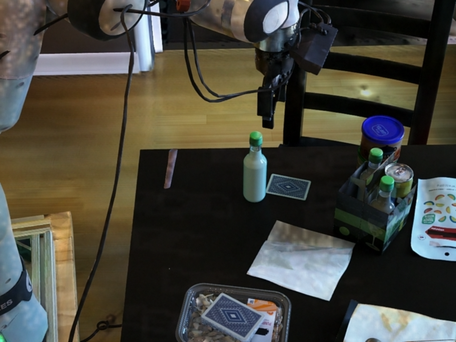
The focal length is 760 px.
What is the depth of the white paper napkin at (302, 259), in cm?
147.6
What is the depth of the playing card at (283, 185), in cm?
163.1
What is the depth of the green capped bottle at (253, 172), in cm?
155.3
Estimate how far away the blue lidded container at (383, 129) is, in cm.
157.3
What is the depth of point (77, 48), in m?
3.26
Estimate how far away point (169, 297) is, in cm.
141.5
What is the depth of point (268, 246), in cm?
150.6
